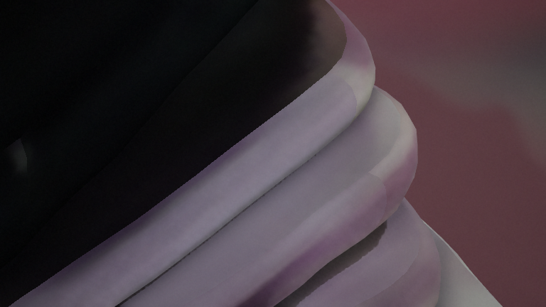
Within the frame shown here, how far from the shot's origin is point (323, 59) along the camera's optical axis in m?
0.595

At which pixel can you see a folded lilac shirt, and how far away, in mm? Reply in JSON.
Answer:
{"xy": [220, 270], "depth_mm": 569}

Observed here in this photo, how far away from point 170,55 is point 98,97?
0.030m

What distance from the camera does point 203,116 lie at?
22.88 inches

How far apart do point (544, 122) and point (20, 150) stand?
2.355 feet

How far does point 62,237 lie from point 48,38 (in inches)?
2.04

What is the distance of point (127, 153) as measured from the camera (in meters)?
0.570

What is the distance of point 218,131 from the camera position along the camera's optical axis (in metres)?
0.580

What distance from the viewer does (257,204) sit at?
585 millimetres

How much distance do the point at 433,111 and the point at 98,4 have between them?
64.7cm

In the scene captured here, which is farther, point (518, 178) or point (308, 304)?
point (518, 178)

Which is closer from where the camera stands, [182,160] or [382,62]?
[182,160]

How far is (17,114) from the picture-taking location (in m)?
0.535

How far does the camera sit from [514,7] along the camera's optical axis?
132.3 centimetres

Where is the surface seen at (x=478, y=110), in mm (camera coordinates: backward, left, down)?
(-1209, -116, -24)

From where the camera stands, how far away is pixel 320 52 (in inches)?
23.49

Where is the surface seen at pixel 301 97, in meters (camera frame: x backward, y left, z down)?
(-0.588, -0.008, -0.015)

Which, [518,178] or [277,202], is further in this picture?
[518,178]
